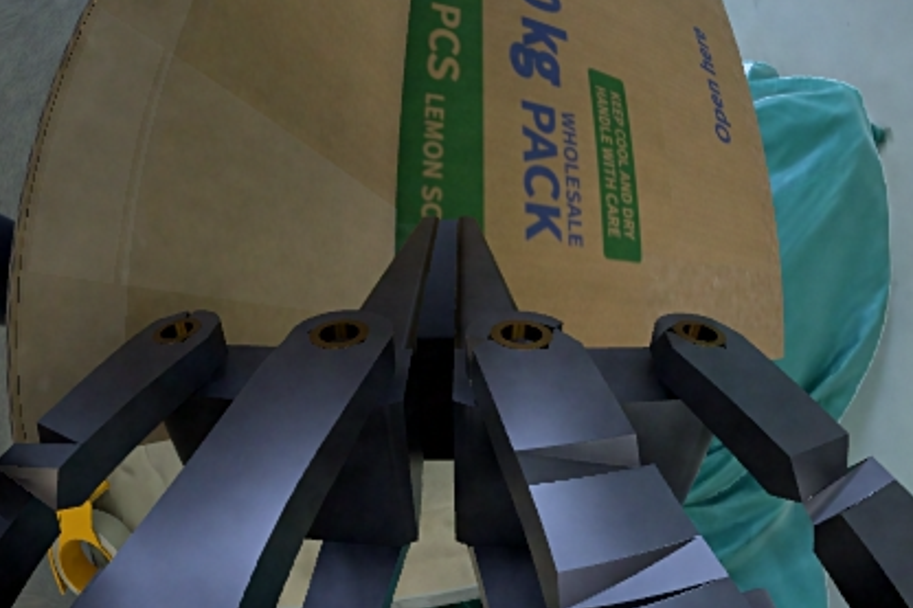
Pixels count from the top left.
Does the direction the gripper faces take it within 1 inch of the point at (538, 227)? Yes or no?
no
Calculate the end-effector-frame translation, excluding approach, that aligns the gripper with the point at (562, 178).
2.1 inches right / 0.3 inches up
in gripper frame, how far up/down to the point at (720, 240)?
1.3 inches down
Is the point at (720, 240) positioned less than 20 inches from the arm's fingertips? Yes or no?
yes
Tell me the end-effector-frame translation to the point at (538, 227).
1.6 inches right / 0.6 inches down / 3.6 inches forward
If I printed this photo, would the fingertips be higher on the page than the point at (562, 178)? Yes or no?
no
